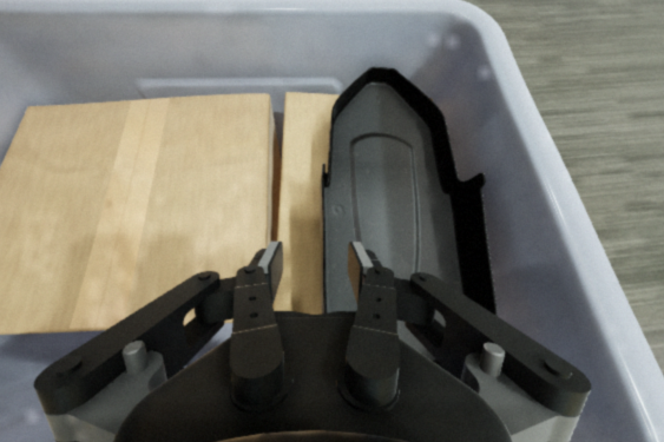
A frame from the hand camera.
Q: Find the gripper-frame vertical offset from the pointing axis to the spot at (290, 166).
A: Up 0.048m
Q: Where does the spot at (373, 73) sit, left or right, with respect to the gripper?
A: Right
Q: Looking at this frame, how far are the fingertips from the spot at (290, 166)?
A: 0.148m
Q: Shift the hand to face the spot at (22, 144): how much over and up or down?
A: Left 0.335m, up 0.072m
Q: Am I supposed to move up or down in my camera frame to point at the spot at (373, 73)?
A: Up
